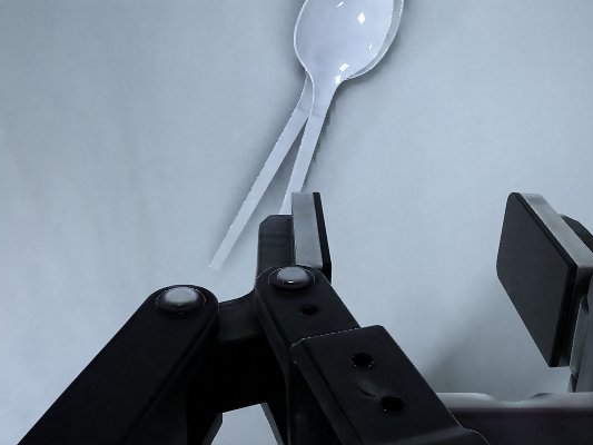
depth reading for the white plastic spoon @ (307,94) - 301mm
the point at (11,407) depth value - 401mm
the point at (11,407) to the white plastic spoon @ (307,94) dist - 249mm
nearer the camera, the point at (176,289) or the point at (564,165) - the point at (176,289)
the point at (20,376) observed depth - 389mm
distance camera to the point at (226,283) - 360mm
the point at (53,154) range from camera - 323mm
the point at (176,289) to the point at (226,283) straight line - 246mm
